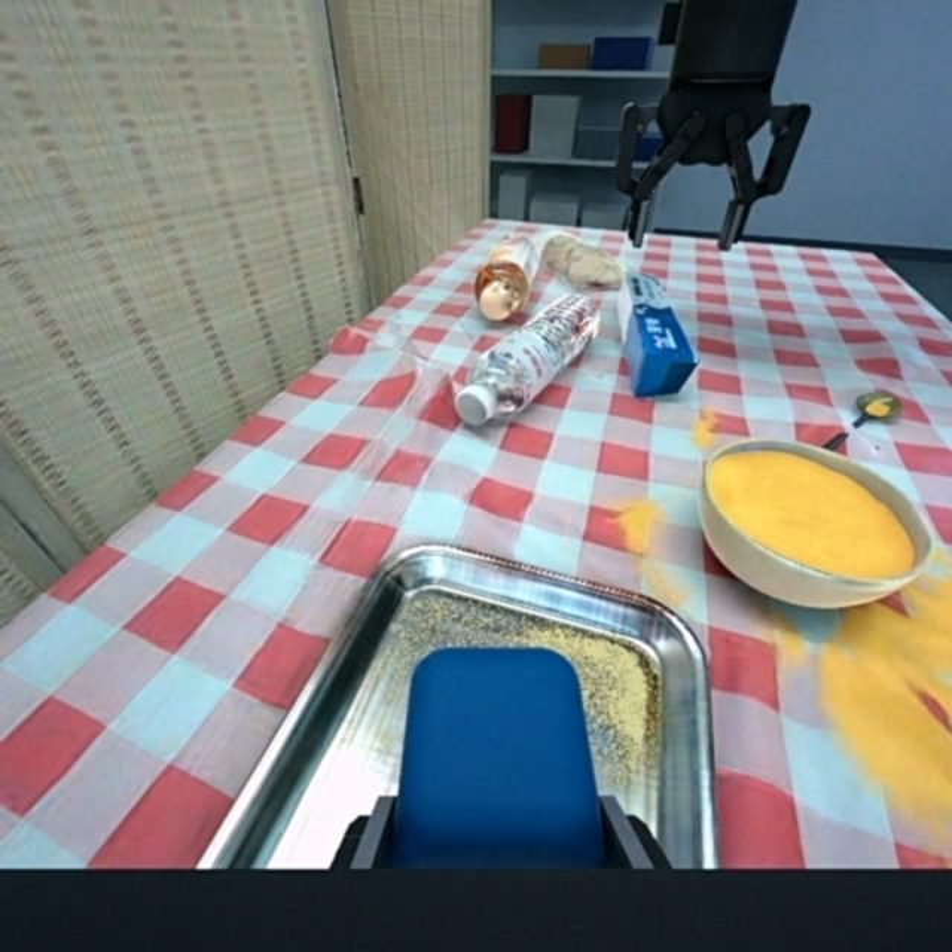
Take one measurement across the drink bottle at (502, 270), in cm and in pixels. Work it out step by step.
True size: about 5.8 cm
Edge pixels: (486, 262), (531, 284)
Size in the image = sqrt((531 - 486)^2 + (284 - 262)^2) = 50 px
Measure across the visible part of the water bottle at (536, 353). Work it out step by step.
True size: about 5.2 cm
Edge pixels: (518, 330), (554, 376)
Size in the image = sqrt((554 - 518)^2 + (376 - 330)^2) = 58 px
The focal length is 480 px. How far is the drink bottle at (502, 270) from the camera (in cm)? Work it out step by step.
Depth = focal length * true size / size in the image = 480 * 5.8 / 50 = 55.7 cm
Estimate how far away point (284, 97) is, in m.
0.493
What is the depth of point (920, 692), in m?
0.242
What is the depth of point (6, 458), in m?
0.419
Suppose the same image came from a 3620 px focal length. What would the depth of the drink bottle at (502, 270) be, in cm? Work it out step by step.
Depth = focal length * true size / size in the image = 3620 * 5.8 / 50 = 419.9 cm
